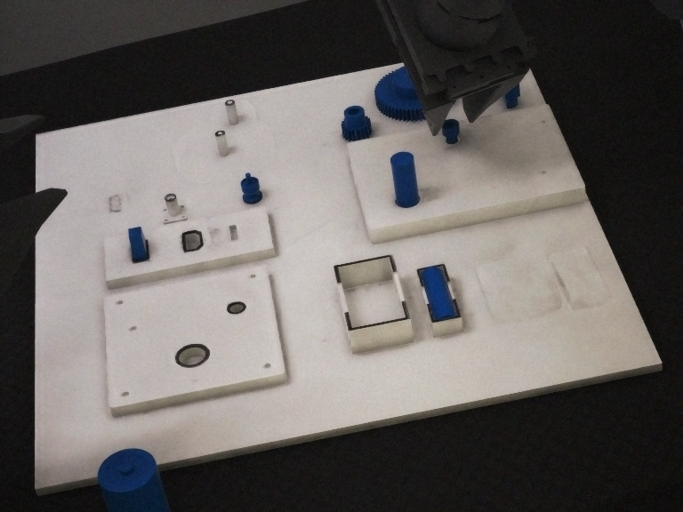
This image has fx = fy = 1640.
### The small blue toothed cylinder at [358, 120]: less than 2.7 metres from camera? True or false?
True

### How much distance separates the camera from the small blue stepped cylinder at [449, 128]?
1.160 metres

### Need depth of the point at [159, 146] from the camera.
1.242 metres

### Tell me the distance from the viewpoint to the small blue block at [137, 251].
1.119 metres

